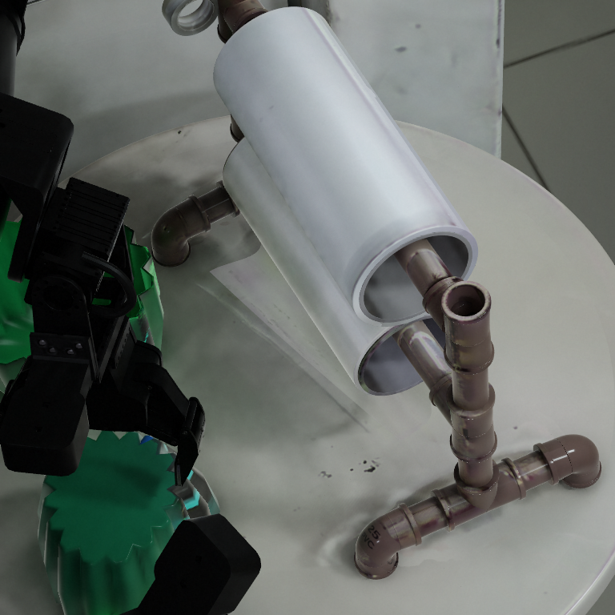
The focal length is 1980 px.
- Find the depth of the clear tape roll seen at [190, 28]. Answer in feet. A rough figure will do. Format: JSON
- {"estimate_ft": 5}
- Find the depth of the brown pipe stand seen at [438, 369]. Answer in feet. A rough figure will do. Format: JSON
- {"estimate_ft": 5}
- Find the depth of the white roll seen at [311, 90]. Answer in feet. A rough figure will do. Format: JSON
- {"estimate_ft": 5}
